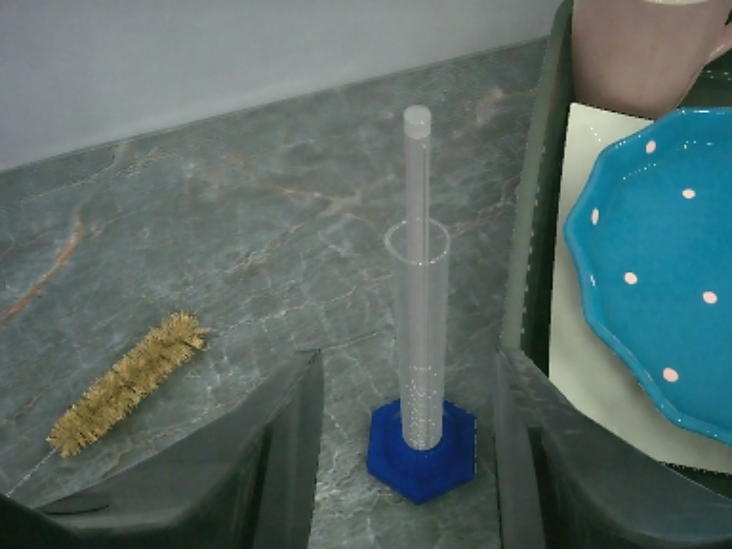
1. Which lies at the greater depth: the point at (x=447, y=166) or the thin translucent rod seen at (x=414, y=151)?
the point at (x=447, y=166)
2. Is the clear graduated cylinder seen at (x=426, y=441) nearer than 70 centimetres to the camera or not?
yes
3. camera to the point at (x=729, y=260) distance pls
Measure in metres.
0.371 metres
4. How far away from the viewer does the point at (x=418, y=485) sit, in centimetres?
36.7 centimetres
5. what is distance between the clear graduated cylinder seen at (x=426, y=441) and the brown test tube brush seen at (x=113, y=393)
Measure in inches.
6.2 inches
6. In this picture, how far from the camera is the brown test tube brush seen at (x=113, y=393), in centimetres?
39.6 centimetres
